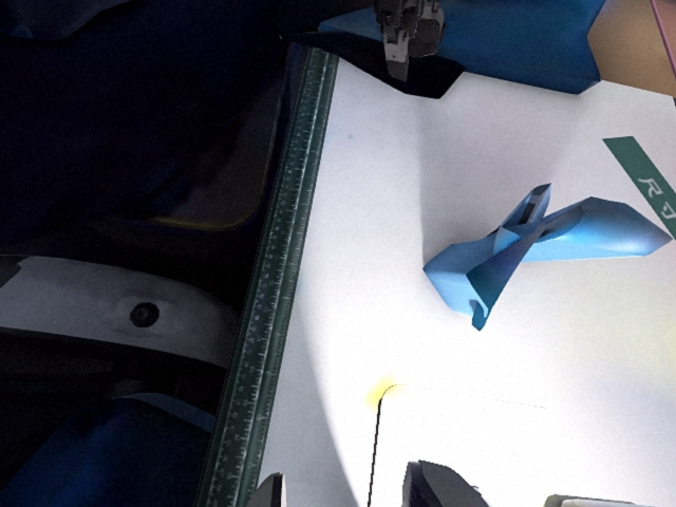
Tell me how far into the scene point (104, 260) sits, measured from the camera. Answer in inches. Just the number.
38.5
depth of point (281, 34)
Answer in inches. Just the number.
16.3
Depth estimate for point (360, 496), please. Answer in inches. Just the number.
9.5
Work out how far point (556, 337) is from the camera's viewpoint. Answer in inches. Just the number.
11.8
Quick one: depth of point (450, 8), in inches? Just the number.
14.6
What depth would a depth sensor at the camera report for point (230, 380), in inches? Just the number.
10.5
